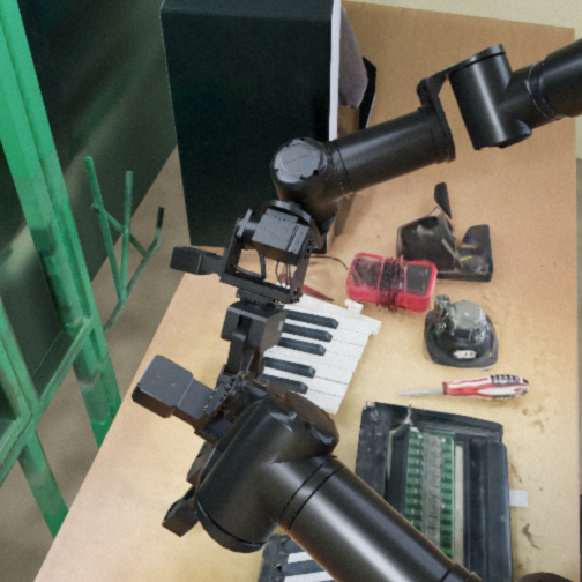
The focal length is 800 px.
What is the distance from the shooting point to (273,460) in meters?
0.672

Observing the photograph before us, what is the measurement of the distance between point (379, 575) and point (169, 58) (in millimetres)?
753

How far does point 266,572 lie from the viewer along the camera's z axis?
0.942 meters

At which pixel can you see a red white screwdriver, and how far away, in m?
(487, 389), 1.105 m

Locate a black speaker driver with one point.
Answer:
(463, 328)

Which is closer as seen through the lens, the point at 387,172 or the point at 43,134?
the point at 43,134

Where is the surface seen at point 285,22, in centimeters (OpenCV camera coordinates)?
(-0.7, -35.3, 104.0)

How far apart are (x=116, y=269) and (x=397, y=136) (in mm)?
523

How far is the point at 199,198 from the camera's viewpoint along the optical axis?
1272 millimetres

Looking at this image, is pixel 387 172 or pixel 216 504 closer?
pixel 216 504

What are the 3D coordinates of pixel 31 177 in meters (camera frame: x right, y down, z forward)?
(-0.298, -0.131, 0.933)

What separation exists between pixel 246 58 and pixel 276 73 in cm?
4.6

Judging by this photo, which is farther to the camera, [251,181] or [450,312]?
[251,181]

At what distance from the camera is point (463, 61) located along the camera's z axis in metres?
0.958

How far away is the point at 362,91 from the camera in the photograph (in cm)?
154.4

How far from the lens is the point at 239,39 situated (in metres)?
1.066

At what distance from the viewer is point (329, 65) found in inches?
42.51

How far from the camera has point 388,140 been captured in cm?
100.2

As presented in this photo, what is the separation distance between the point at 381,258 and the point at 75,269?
0.462 m

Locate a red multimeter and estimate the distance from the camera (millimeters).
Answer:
(427,273), 1238 millimeters
